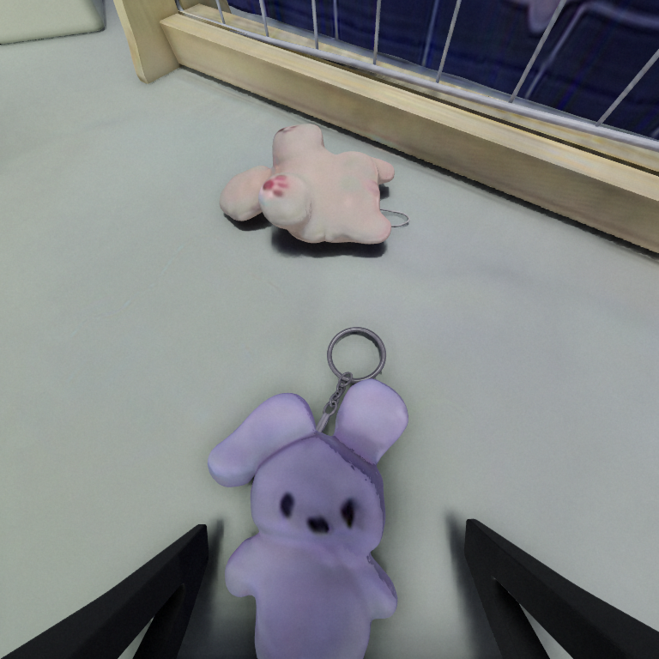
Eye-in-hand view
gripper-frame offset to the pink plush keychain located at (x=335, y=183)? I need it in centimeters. Right 0.1 cm, up 14.4 cm, forward 7.7 cm.
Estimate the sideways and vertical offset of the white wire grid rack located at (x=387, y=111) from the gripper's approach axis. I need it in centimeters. Right 3.8 cm, up 20.9 cm.
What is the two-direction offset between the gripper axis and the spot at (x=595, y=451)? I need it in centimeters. Right 11.8 cm, up 1.3 cm.
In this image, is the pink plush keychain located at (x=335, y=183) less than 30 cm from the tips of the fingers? Yep.
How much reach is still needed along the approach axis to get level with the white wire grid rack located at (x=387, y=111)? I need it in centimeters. 12.5 cm.
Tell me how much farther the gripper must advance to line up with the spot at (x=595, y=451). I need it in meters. 0.030 m.
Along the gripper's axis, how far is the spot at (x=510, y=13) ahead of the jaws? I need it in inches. 6.5 in.
